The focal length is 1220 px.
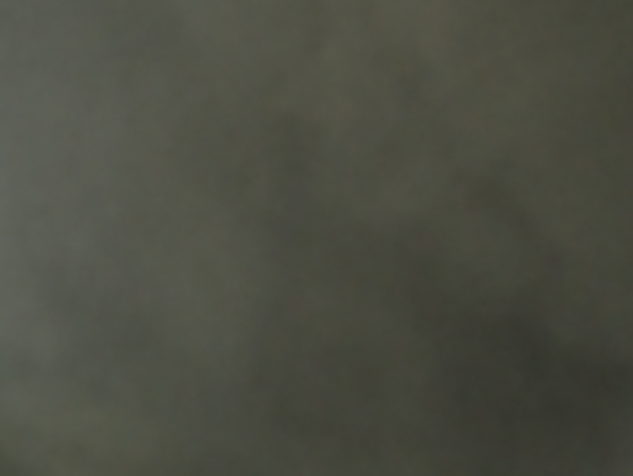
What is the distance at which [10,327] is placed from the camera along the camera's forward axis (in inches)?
7.79

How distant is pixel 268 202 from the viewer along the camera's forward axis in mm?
186

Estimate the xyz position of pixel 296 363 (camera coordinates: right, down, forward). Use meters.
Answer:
(-0.003, 0.019, 0.183)

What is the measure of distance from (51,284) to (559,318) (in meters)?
0.08

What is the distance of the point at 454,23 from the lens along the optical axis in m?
0.18

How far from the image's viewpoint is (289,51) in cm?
18.7

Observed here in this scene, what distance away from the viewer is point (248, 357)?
0.19m

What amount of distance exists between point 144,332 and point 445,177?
5.3 centimetres

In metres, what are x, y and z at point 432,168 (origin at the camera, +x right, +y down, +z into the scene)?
(0.017, -0.010, 0.180)

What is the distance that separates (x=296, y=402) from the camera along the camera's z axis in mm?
183

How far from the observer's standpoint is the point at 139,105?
0.636ft

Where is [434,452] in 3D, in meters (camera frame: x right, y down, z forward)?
(0.017, 0.031, 0.177)

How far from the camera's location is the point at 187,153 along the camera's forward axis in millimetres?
191

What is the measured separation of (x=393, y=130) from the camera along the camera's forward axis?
7.15 inches
